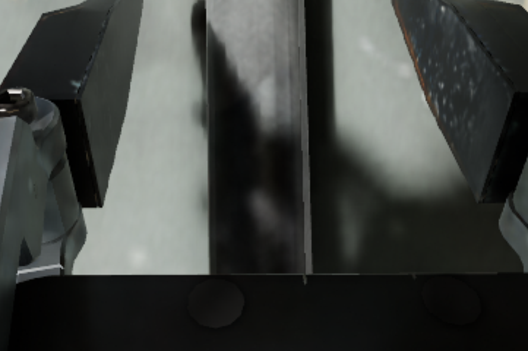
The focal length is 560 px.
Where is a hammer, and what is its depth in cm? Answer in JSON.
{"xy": [262, 68], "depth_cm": 12.3}
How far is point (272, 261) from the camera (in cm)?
11.8
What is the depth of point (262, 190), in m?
0.120
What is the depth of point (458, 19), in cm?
9.1
